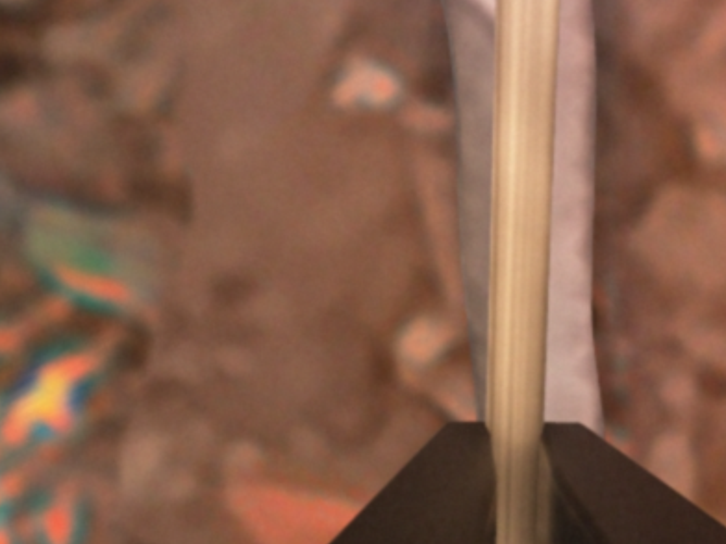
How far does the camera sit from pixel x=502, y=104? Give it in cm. 9.3 centimeters
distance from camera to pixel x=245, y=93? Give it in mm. 165 millimeters
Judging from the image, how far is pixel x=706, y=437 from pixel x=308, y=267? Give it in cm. 6.7 centimeters
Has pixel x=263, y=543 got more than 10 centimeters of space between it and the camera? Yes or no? yes
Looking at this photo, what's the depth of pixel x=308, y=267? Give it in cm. 17.6 centimeters
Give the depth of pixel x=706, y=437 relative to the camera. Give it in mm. 180 millimeters
